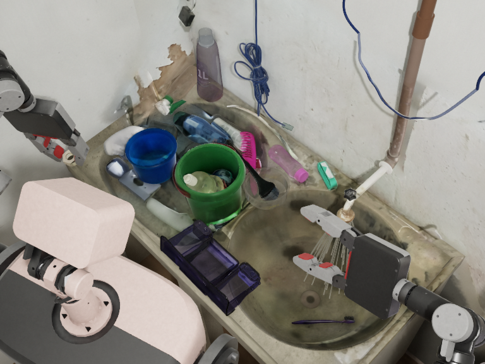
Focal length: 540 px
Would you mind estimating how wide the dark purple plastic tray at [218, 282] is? 0.13m
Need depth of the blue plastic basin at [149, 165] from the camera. 1.77m
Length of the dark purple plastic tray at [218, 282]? 0.26m
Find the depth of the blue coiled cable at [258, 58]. 1.58m
